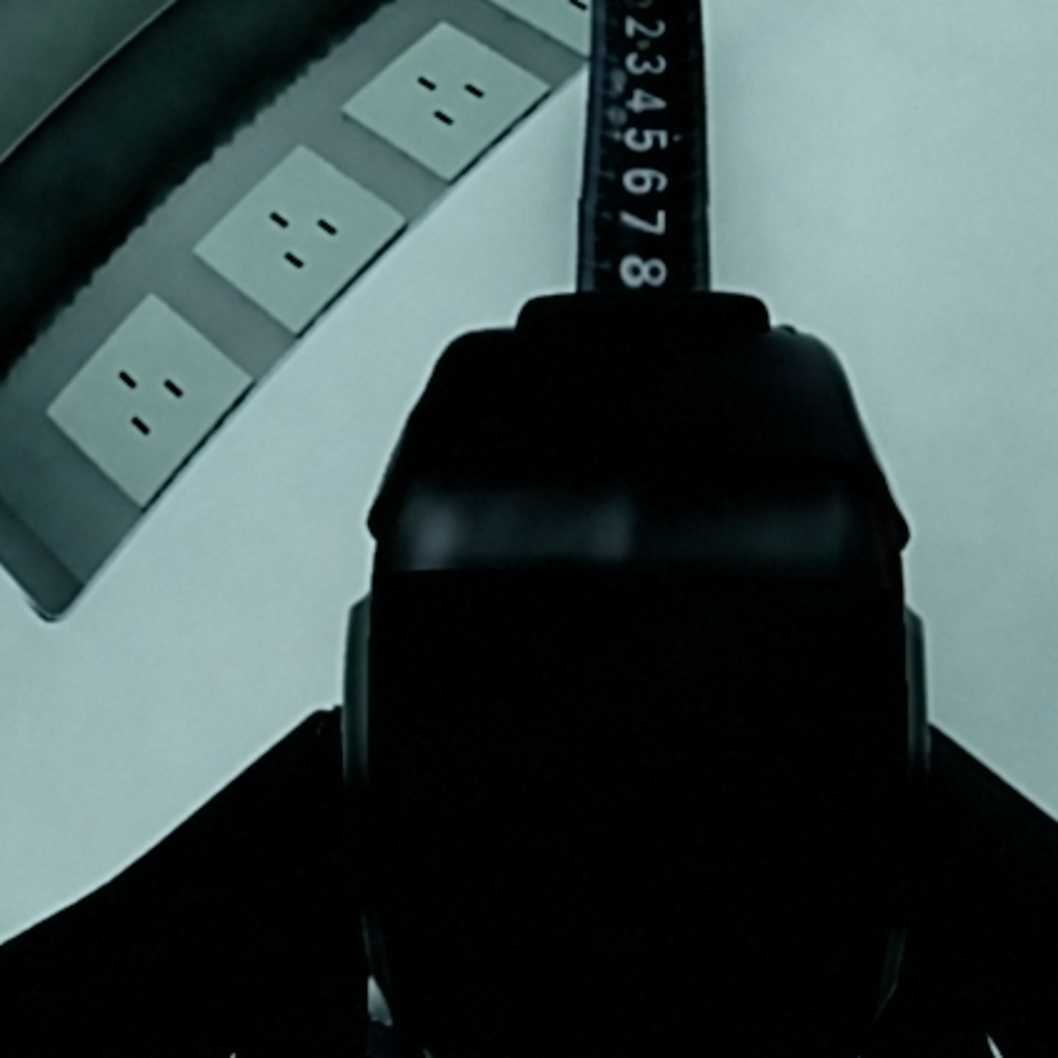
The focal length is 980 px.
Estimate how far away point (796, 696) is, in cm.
6.3
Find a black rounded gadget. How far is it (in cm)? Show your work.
Position in the image: (716, 523)
Endpoints: (367, 527), (907, 527)
Apparent span = 907 - 367 = 540 px
True span ~ 4.1 cm
Depth = focal length * true span / apparent span = 980 * 4.1 / 540 = 7.4 cm
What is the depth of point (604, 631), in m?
0.064
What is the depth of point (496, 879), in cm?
6.2
